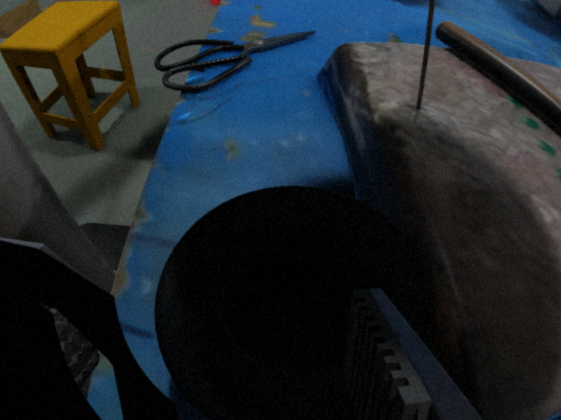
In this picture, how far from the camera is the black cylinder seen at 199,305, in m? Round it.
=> 0.14 meters
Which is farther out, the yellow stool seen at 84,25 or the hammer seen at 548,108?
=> The yellow stool
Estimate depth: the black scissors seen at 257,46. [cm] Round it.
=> 38 centimeters
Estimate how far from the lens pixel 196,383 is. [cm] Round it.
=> 12 centimeters
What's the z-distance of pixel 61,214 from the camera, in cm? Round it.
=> 53 centimeters
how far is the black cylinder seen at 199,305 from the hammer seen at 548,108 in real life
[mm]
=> 314 millimeters
